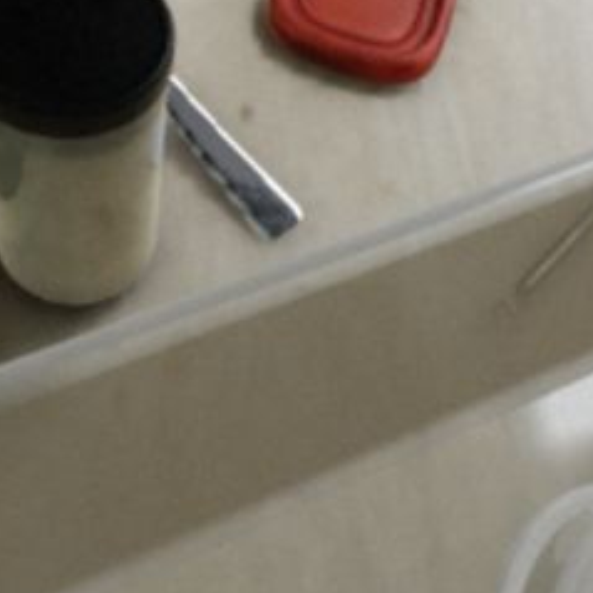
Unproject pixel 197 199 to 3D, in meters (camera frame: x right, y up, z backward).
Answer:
(-0.032, 0.032, -0.344)

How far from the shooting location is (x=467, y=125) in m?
0.373

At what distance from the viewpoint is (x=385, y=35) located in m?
0.375

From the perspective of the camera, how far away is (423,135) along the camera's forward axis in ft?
1.207

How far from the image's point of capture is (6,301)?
1.048 ft

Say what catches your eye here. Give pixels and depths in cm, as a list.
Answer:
- red lid [365, 23]: 37.6 cm

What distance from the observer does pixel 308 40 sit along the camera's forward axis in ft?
1.200

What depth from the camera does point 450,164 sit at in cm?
36.4

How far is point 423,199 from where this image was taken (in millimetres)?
357

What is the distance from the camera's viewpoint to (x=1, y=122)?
0.242 metres
